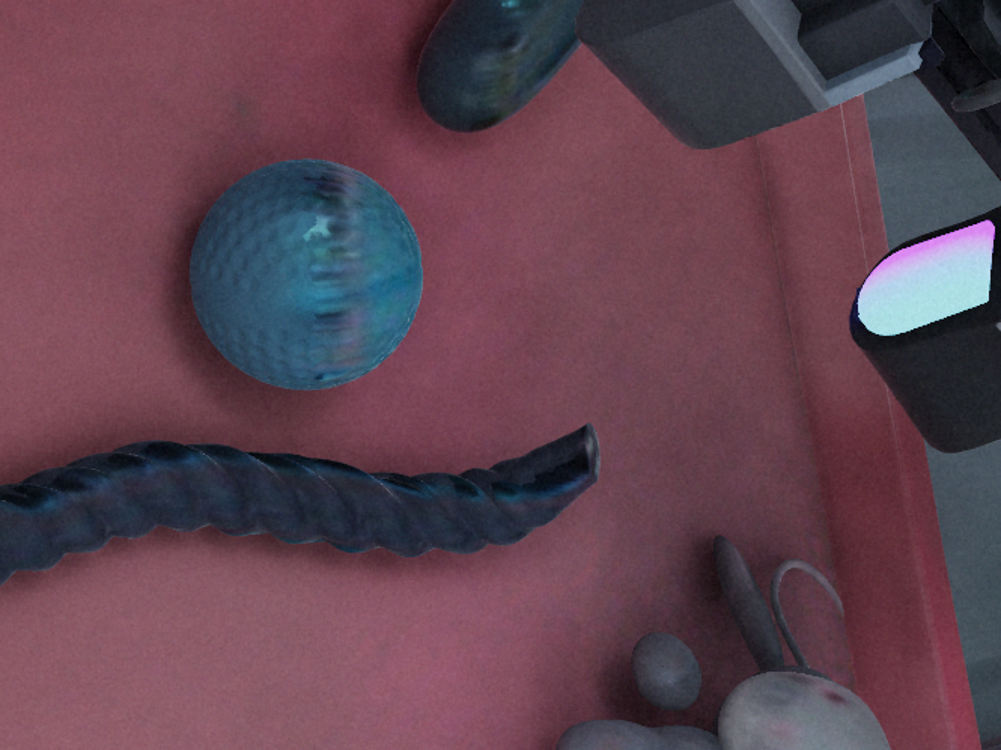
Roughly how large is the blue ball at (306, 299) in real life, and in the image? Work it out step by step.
Physical size ≈ 4.1 cm
Edge pixels: (306, 158), (306, 390)
Size in the image = 390 − 158 = 232 px
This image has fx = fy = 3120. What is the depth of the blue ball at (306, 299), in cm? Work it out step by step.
Distance = focal length × physical size ÷ size in the image = 3120 × 4.1 ÷ 232 = 55.1 cm
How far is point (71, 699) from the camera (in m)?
0.540
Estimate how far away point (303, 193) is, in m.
0.541
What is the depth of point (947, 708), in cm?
64.8
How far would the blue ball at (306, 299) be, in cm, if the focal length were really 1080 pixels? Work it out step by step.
Distance = focal length × physical size ÷ size in the image = 1080 × 4.1 ÷ 232 = 19.1 cm
